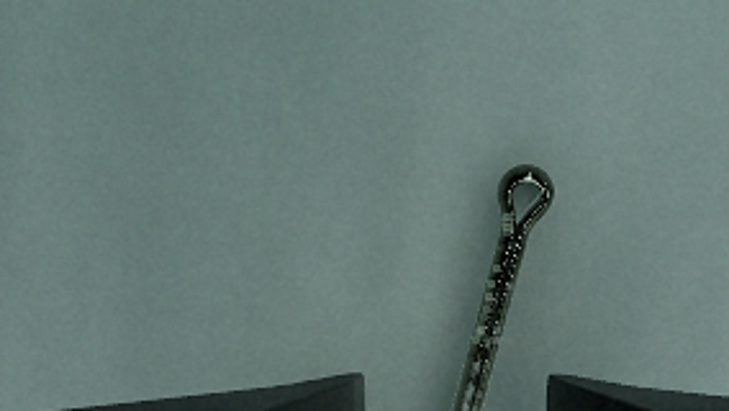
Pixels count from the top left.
Input: How much is the distance from the large cotter pin at (473, 371) to the surface at (643, 350)?
Options: 0.6 centimetres | 1.0 centimetres | 1.6 centimetres | 2.8 centimetres
Output: 2.8 centimetres
Input: Camera distance of the large cotter pin at (473, 371)?
Options: 3.7 centimetres | 8.2 centimetres | 18.0 centimetres
Output: 18.0 centimetres
Input: For this image, determine the depth of the surface at (648, 224).
Options: 11.7 centimetres | 17.6 centimetres | 26.5 centimetres
Output: 17.6 centimetres
Input: how far is the surface at (24, 52) from the surface at (648, 224) in real life
Options: 4.9 centimetres | 9.7 centimetres | 18.9 centimetres
Output: 9.7 centimetres
Input: i need the depth for the surface at (643, 350)
Options: 18.2 centimetres | 37.6 centimetres
Output: 18.2 centimetres
Input: Is the surface at (637, 283) less than 8.7 centimetres out from the lens?
Options: Yes | No
Output: No
Input: Estimate the real-world distance between the surface at (666, 181) and the surface at (637, 283). In centimetres, please.
Output: 1.7 centimetres.
